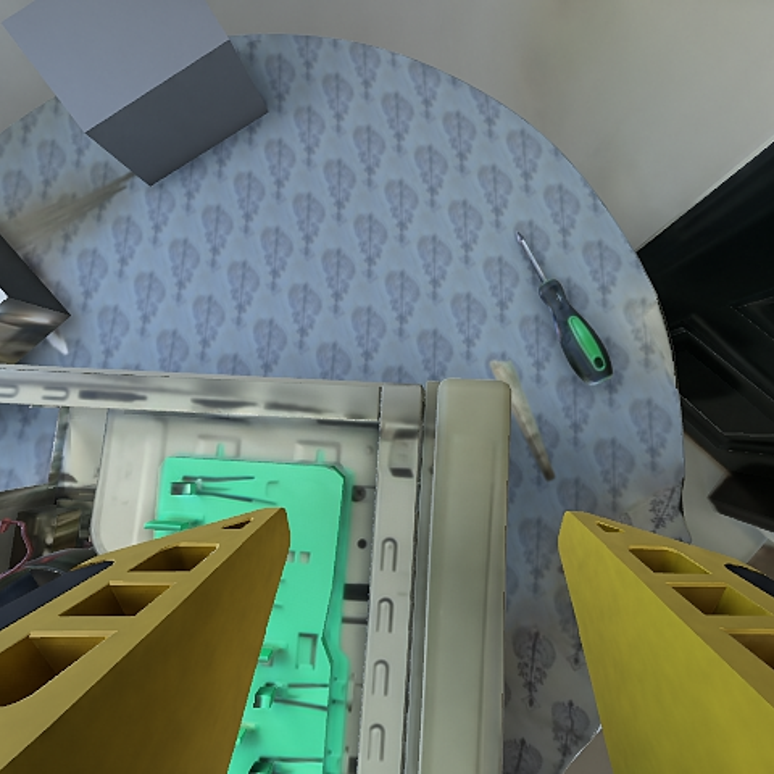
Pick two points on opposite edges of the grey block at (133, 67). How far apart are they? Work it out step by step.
Actual size ≈ 15.1 cm
Endpoints: (67, 109), (215, 16)
Size in pixels = √((215 - 67)² + (109 - 16)²) = 175 px
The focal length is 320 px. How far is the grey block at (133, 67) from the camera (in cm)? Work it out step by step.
Distance = focal length × actual size / size in pixels = 320 × 15.1 / 175 = 27.6 cm
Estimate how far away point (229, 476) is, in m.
0.143
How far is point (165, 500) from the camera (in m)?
0.143
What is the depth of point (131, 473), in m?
0.148
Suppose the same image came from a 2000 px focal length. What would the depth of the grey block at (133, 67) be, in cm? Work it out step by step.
Distance = focal length × actual size / size in pixels = 2000 × 15.1 / 175 = 172.6 cm
